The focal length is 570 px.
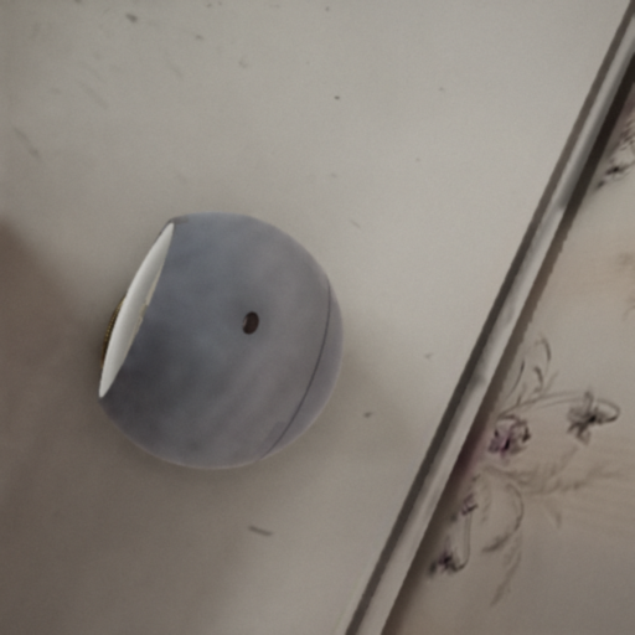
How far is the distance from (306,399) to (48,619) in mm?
142

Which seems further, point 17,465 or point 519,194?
point 519,194

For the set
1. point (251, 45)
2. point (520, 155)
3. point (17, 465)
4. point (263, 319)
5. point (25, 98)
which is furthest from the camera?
point (520, 155)

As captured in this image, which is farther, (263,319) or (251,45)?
(251,45)

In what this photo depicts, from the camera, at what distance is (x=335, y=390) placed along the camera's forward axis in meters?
0.263

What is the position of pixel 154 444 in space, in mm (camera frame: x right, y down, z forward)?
(-50, 39, 175)

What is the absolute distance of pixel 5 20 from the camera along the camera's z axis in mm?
261

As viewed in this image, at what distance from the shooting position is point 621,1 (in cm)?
35.1

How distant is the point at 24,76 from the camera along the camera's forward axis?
0.258 m

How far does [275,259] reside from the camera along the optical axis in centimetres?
17.4

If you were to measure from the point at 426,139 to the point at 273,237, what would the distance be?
0.154 meters

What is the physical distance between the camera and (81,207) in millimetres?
252

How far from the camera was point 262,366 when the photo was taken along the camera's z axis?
16.4 centimetres

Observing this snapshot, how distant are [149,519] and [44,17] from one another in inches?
9.16

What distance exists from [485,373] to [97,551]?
198 mm

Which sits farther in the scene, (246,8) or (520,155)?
(520,155)

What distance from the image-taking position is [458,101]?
0.309m

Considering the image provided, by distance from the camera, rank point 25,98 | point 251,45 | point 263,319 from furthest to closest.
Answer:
point 251,45 → point 25,98 → point 263,319

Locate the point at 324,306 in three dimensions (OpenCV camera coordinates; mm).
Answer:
(2, -3, 182)

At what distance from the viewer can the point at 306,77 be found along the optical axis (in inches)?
11.45

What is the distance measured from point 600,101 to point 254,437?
1.005 ft

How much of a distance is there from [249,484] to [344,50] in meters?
0.224

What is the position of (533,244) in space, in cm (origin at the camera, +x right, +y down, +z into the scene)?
(12.0, -4.0, 31.4)
